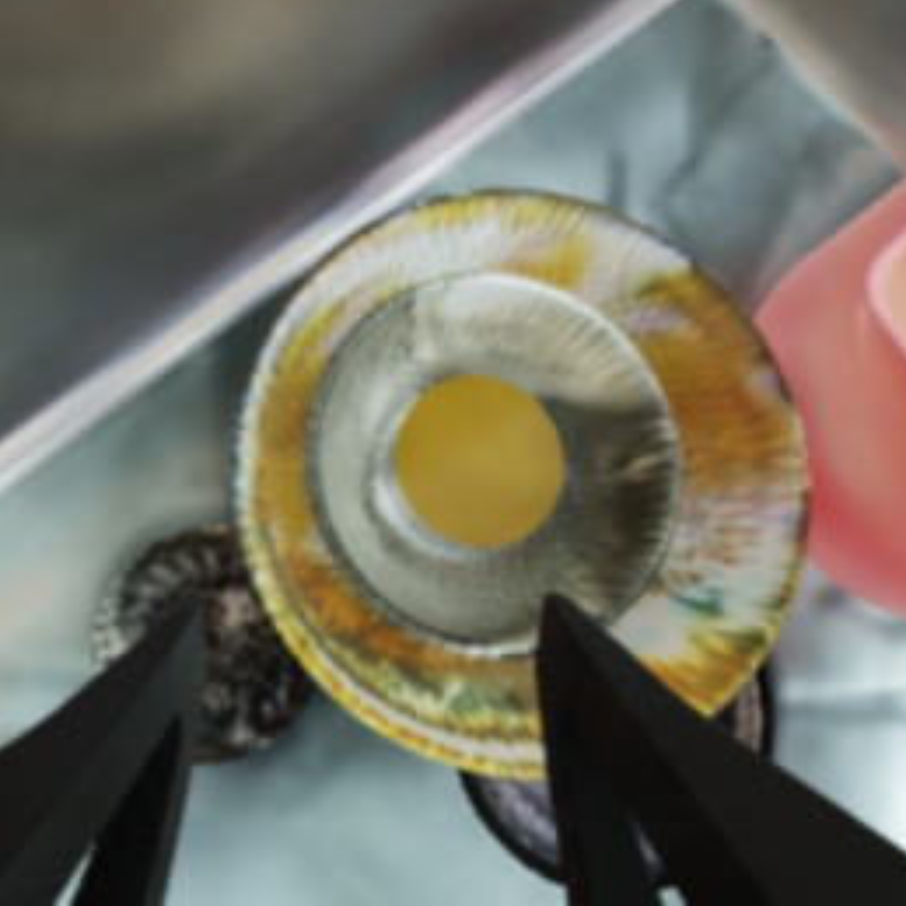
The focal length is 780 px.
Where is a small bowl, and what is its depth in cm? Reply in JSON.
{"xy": [564, 470], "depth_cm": 27.5}
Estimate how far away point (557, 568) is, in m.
0.258
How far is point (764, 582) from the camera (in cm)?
23.6
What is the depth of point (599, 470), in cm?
26.5
